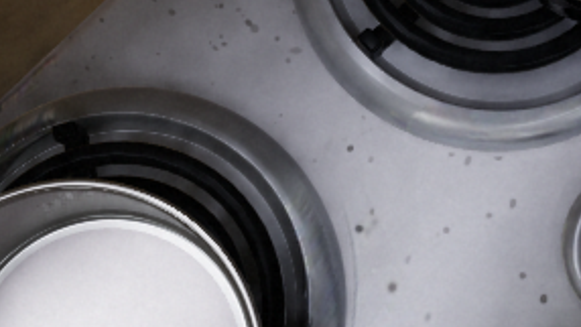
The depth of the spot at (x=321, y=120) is 245 millimeters.
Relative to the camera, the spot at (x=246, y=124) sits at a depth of 240 millimeters.
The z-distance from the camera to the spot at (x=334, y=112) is 245 millimeters.
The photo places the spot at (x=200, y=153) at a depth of 242 millimeters.
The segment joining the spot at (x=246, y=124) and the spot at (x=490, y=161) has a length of 75 millimeters.
